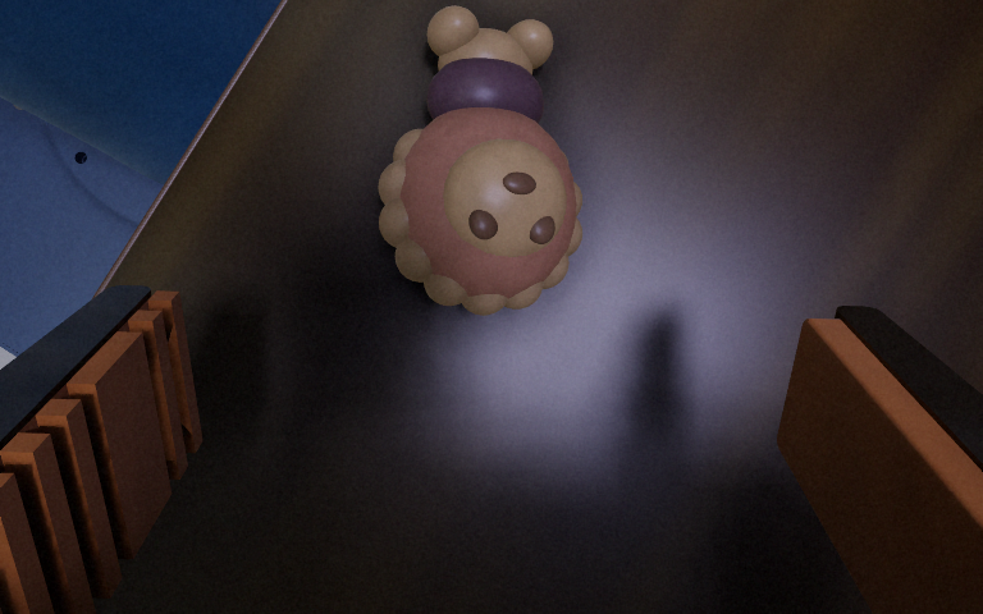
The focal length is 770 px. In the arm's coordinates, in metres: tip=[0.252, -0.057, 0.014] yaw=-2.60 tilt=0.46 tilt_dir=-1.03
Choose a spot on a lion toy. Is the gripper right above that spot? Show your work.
Lion toy: at (495, 246)
Where the gripper would land: (489, 352)
Offset right in the picture ≈ 0.001 m
Offset up in the picture ≈ 0.015 m
Picture right, in the arm's axes = (cos(yaw), sin(yaw)) = (cos(-2.60), sin(-2.60)) = (-0.857, -0.516)
Picture up, in the arm's axes = (-sin(yaw), cos(yaw)) = (0.516, -0.857)
Move = offset right * picture right + offset up * picture up = 0.001 * (-0.857, -0.516) + 0.015 * (0.516, -0.857) = (0.007, -0.013) m
Goal = tip + move = (0.252, -0.057) + (0.007, -0.013) = (0.259, -0.070) m
Length of the move = sqrt(0.007^2 + (-0.013)^2) = 0.015 m
Lined up (within 0.02 m)? 0.015 < 0.02, so yes
